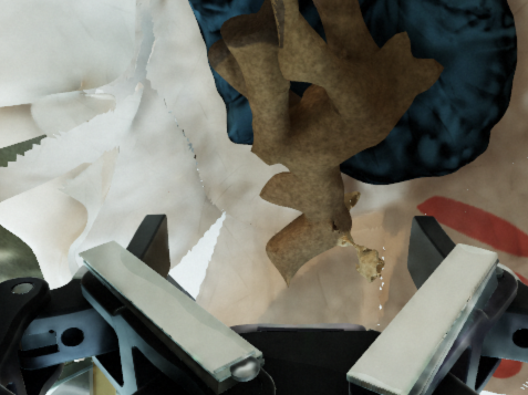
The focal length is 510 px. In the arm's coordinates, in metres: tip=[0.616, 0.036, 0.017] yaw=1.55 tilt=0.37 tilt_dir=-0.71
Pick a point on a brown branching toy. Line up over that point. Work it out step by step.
Brown branching toy: at (345, 97)
Spot straight below the gripper: (331, 87)
Gap right in the picture ≈ 0.008 m
Gap up in the picture ≈ -0.006 m
Picture right, in the arm's axes = (cos(yaw), sin(yaw)) = (cos(1.55), sin(1.55)) = (0.021, 1.000)
Picture up, in the arm's axes = (-sin(yaw), cos(yaw)) = (-1.000, 0.021)
Move = gap right * picture right + gap up * picture up = 0.008 * (0.021, 1.000) + (-0.006) * (-1.000, 0.021) = (0.006, 0.008) m
Target = tip + move = (0.616, 0.036) + (0.006, 0.008) = (0.622, 0.044) m
Length of the move = sqrt(0.006^2 + 0.008^2) = 0.010 m
Lined up before moving (within 0.02 m)? 0.010 < 0.02, so yes
